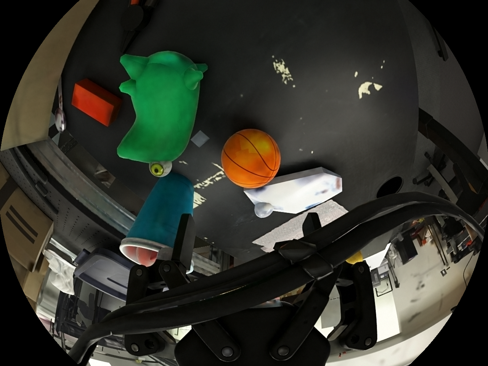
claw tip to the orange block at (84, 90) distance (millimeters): 234
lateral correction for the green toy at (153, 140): left
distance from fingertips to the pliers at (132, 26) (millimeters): 206
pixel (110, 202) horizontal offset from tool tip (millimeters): left 260
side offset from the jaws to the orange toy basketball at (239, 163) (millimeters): left 8
